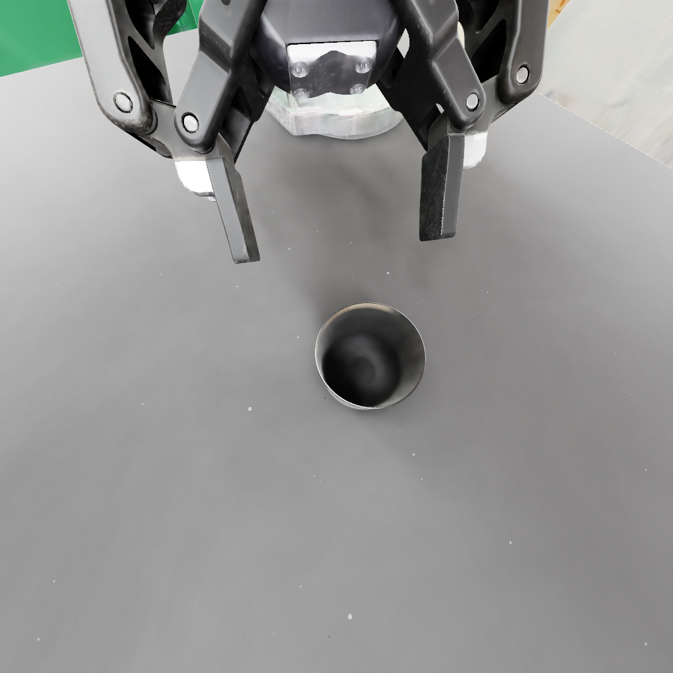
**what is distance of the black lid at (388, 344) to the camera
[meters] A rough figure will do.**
Approx. 0.14 m

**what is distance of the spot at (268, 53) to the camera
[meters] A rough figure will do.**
Approx. 0.07 m

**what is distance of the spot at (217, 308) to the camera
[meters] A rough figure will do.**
Approx. 0.17 m

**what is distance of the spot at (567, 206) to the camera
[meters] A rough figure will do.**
Approx. 0.21 m

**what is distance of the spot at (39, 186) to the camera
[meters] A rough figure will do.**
Approx. 0.22 m

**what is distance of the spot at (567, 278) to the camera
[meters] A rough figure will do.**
Approx. 0.18 m

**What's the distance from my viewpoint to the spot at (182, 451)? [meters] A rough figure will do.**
Approx. 0.14 m

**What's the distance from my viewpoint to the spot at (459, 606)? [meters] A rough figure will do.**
Approx. 0.11 m

